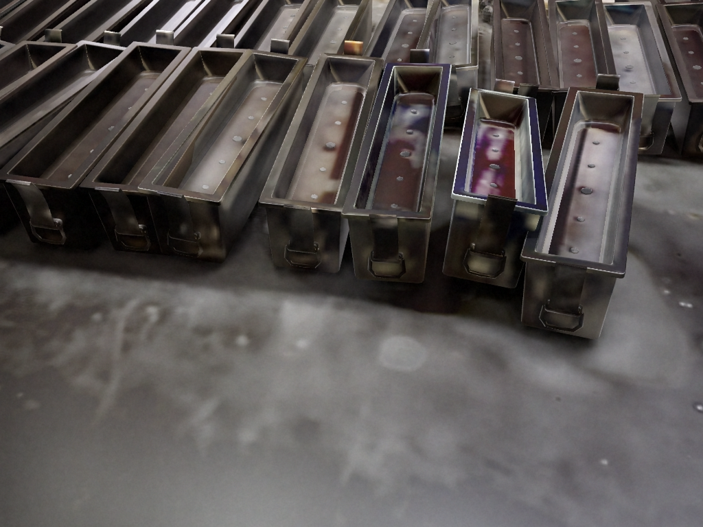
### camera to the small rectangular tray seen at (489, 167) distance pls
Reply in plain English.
Approximately 28.0 cm.

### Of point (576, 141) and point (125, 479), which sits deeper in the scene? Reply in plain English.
Point (576, 141) lies farther out.

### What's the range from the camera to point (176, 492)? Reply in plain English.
About 18.4 cm from the camera.

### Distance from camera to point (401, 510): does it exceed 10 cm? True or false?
true

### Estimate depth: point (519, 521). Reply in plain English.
I'd estimate 17.8 cm.

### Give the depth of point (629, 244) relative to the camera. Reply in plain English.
Depth: 28.5 cm.

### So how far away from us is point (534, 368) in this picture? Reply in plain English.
Around 22.4 cm.

